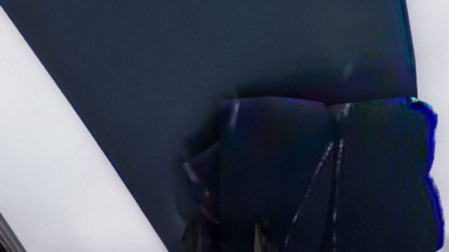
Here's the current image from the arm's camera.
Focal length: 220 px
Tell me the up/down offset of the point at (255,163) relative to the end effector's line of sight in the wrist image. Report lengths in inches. up 1.5 in
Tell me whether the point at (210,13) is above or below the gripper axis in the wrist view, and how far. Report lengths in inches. up 4.6 in
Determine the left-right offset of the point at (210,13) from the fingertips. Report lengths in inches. left 0.3 in
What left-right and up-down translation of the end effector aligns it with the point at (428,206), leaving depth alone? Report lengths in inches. right 5.1 in, then up 0.1 in
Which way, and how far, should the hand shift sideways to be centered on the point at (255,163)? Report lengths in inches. right 0.6 in
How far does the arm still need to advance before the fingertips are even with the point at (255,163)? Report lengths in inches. 0.6 in
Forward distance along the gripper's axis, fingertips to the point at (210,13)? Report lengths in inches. 1.1 in
